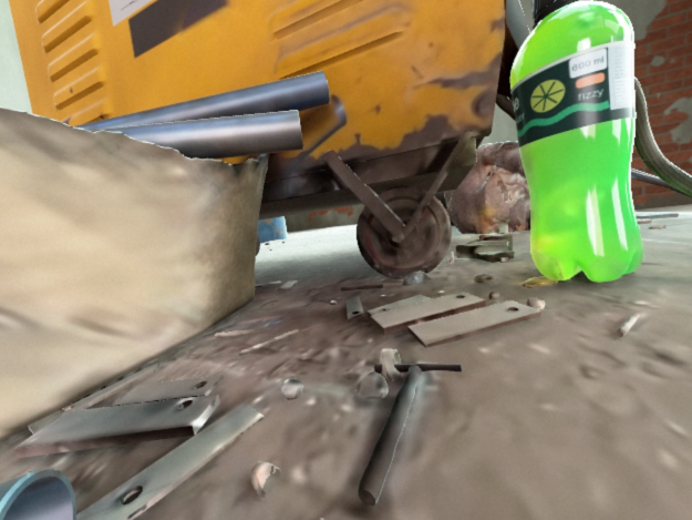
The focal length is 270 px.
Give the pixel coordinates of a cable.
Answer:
(678,177)

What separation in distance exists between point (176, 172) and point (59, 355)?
0.113m

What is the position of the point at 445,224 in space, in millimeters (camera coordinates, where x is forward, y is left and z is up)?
(264, -98, 34)

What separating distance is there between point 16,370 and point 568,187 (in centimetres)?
32.7

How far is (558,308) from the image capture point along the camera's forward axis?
6.40 inches

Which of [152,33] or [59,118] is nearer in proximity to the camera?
[152,33]

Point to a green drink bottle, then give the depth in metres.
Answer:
[584,212], 0.183 metres

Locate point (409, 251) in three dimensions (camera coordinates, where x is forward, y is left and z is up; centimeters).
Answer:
(29.1, -6.8, 0.9)

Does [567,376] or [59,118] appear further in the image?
[59,118]

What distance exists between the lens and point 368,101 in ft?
0.792

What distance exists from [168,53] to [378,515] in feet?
1.491

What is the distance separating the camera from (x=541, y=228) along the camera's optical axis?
20.5cm

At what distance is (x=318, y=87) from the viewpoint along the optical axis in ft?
0.723

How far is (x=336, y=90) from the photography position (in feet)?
0.822

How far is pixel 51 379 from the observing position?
0.130 meters

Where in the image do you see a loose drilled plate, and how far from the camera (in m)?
(91, 400), 0.137 m

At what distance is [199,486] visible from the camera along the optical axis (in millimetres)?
80

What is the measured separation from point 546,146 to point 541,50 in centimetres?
6.1

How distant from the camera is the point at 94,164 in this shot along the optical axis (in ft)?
0.433

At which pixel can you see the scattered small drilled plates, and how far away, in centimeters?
(47, 440), 10.7 centimeters

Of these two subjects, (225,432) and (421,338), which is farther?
(421,338)
